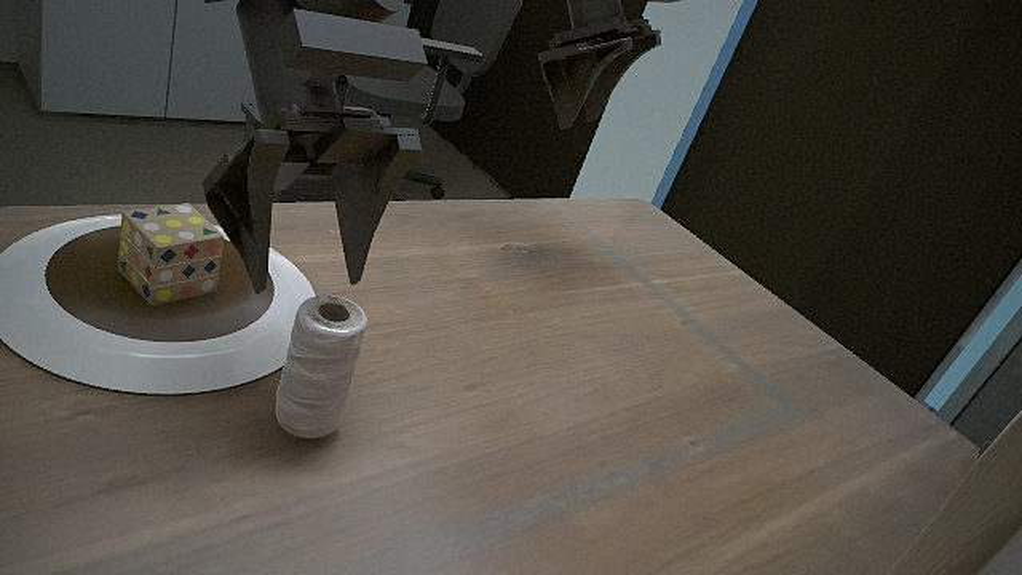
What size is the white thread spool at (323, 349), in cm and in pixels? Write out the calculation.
Physical span ~ 10.8 cm
Edges: (302, 437), (337, 295)
Apparent span = sqrt((337 - 302)**2 + (437 - 295)**2) = 146 px
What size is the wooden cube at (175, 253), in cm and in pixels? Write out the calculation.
Physical span ~ 8.5 cm
Edges: (118, 261), (221, 247)
Apparent span = sqrt((221 - 118)**2 + (261 - 247)**2) = 104 px
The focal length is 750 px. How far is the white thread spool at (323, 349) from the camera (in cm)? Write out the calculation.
Depth = focal length * physical span / apparent span = 750 * 10.8 / 146 = 55.5 cm
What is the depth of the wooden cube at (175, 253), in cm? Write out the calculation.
Depth = focal length * physical span / apparent span = 750 * 8.5 / 104 = 61.3 cm
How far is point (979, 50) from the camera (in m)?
1.89
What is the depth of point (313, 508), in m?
0.51
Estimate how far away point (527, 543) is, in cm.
53.9
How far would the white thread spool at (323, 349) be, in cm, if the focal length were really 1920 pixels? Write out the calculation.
Depth = focal length * physical span / apparent span = 1920 * 10.8 / 146 = 142.0 cm
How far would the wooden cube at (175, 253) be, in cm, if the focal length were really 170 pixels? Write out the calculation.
Depth = focal length * physical span / apparent span = 170 * 8.5 / 104 = 13.9 cm
